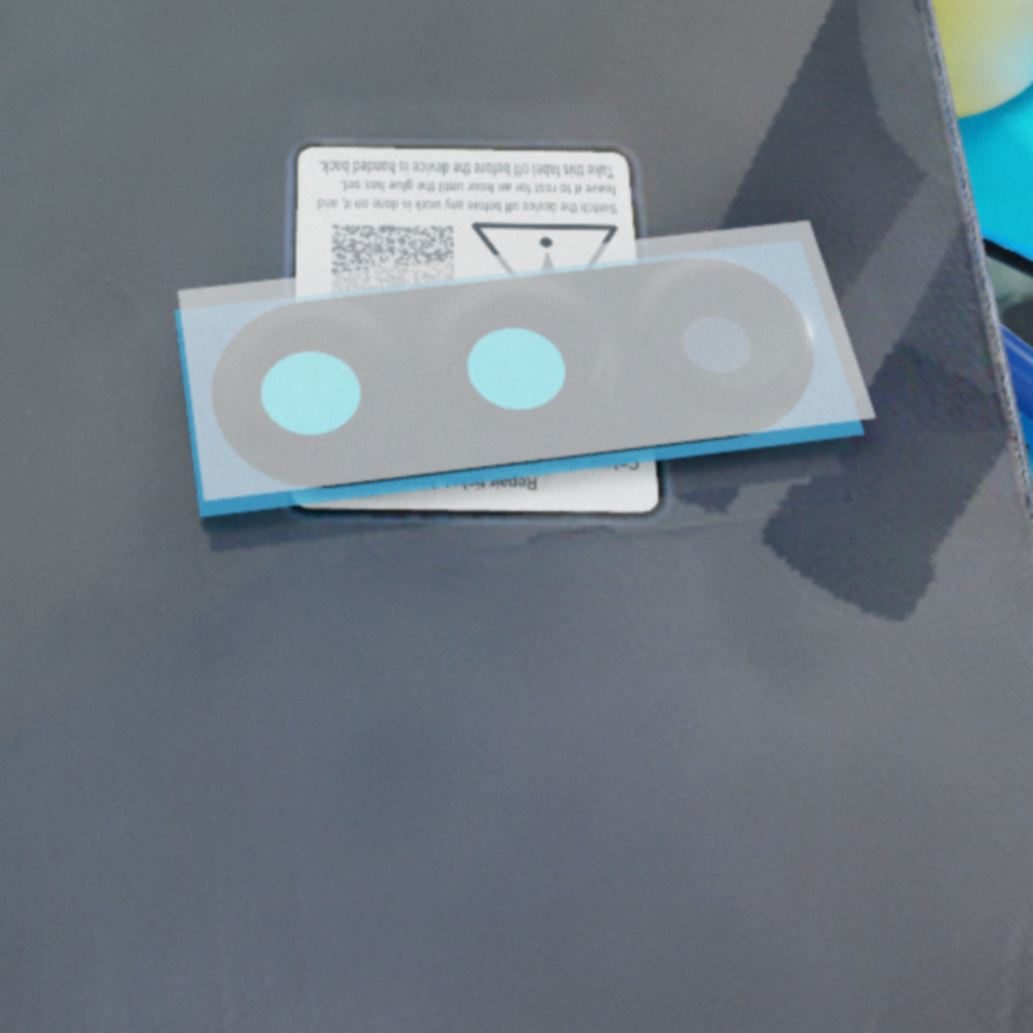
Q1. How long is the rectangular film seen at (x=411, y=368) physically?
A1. 0.045m.

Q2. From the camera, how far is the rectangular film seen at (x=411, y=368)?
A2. 0.110m.

